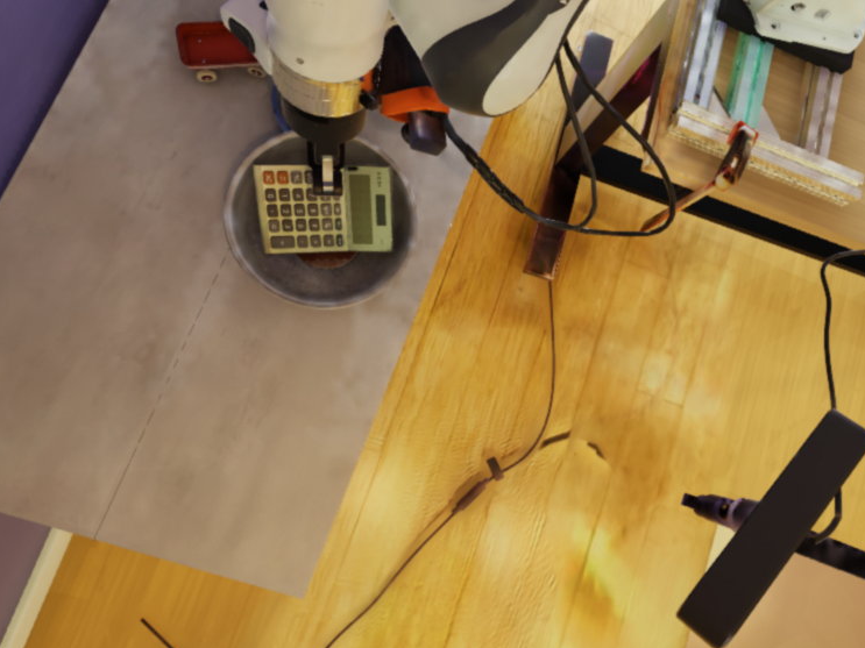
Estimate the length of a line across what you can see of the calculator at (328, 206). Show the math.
Real span ≈ 14.3 cm
Edge pixels: (258, 208), (394, 206)
Apparent span = √((394 − 258)² + (208 − 206)²) = 136 px
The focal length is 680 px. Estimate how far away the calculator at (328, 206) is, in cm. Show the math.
Distance = focal length × real span ÷ apparent span = 680 × 14.3 ÷ 136 = 71.5 cm
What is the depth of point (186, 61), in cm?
76.1
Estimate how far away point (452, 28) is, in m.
0.474
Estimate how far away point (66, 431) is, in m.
0.715
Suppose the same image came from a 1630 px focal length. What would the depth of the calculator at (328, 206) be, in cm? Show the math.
Distance = focal length × real span ÷ apparent span = 1630 × 14.3 ÷ 136 = 171.4 cm
